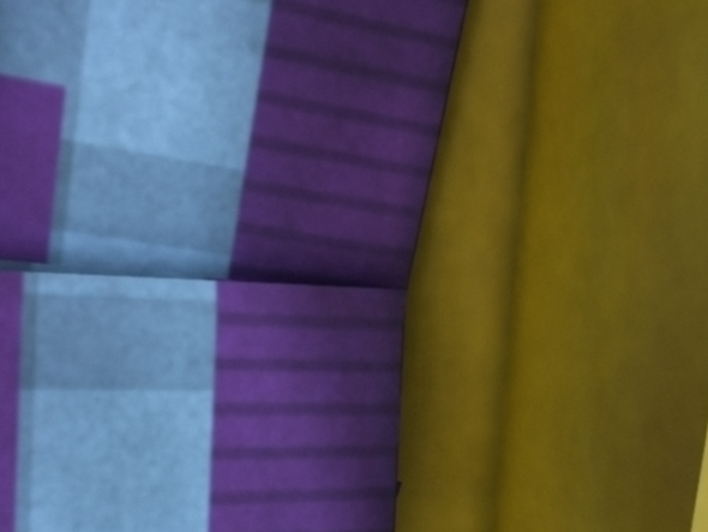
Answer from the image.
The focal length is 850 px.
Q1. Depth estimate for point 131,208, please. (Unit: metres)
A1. 0.134 m.

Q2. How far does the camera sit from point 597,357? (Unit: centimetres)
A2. 12.9 cm.

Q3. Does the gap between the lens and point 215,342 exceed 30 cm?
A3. No.

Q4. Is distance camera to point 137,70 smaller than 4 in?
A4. No.

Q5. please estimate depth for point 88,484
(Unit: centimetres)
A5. 12.5 cm.

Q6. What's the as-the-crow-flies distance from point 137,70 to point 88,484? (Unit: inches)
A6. 2.5 in.

